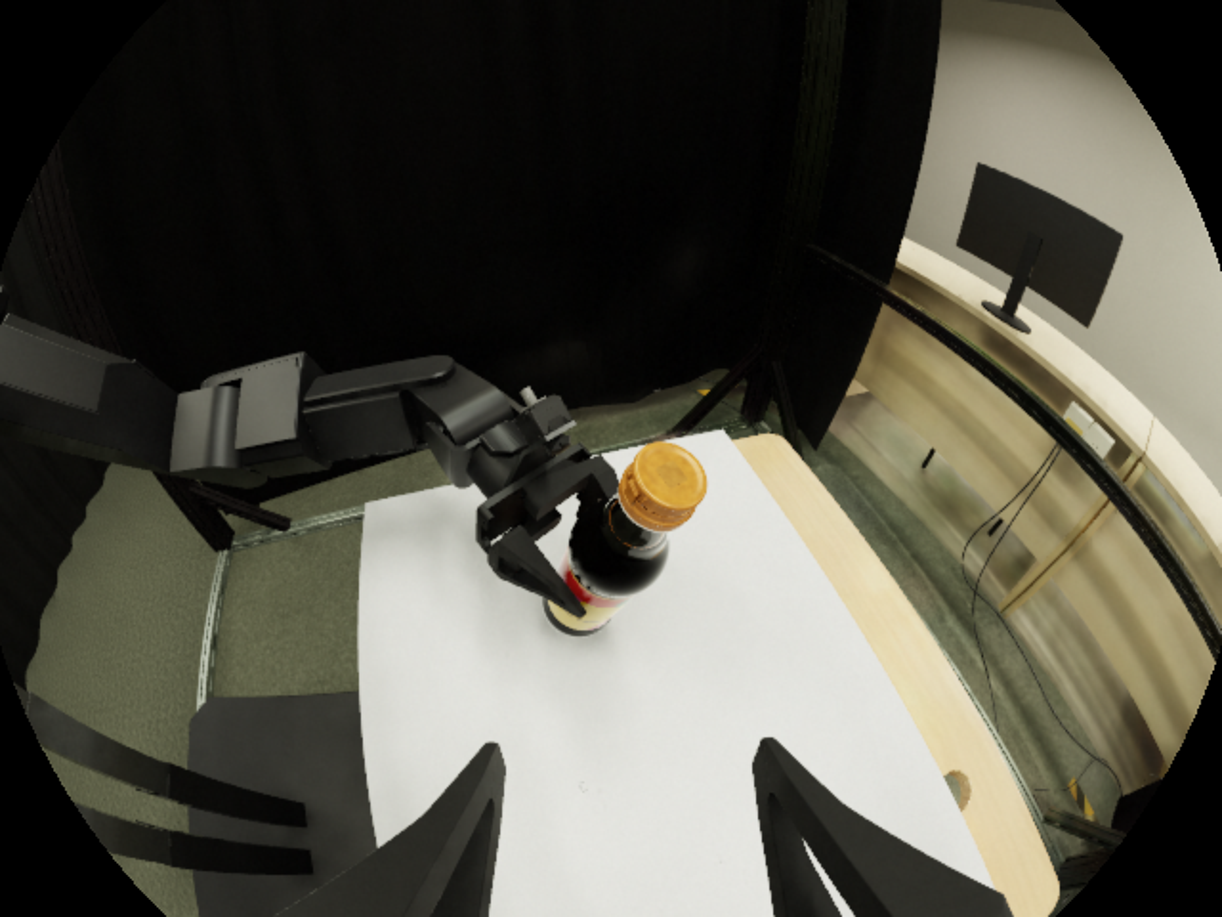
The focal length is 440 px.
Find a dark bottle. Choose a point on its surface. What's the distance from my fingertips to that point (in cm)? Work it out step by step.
Where the fingertips would meet: at (631, 760), depth ≈ 9.5 cm
Dark bottle: at (646, 507), depth ≈ 21.0 cm
Ahead = object depth - fingertip depth = 21.0 - 9.5 = 11.5 cm
Right of the fingertips ≈ 1.2 cm
Down from the fingertips ≈ -5.4 cm
Total distance = √(ahead² + right² + down²) = √(11.5² + 1.2² + (-5.4)²) = 12.8 cm
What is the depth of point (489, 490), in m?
0.33
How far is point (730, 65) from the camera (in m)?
0.91
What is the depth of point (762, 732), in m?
0.32
